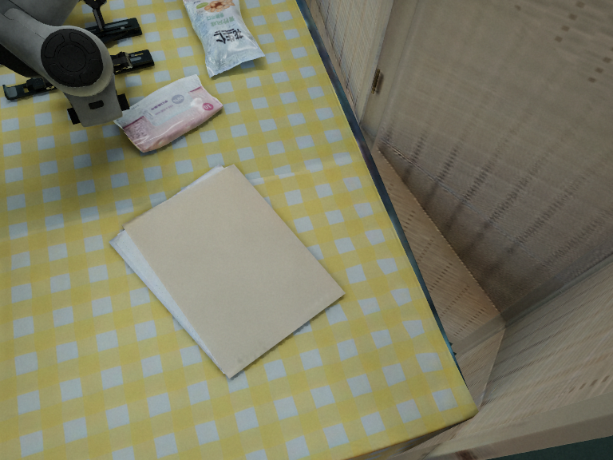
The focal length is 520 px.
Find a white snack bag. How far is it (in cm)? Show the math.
Location: (210, 25)
Endpoints: (199, 38), (244, 22)
Apparent span = √((244 − 199)² + (38 − 22)²) = 48 px
Physical span ≈ 9.3 cm
Depth = focal length × physical span ÷ apparent span = 520 × 9.3 ÷ 48 = 100.8 cm
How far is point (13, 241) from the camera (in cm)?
80.5
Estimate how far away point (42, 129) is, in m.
0.907
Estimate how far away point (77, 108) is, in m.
0.781
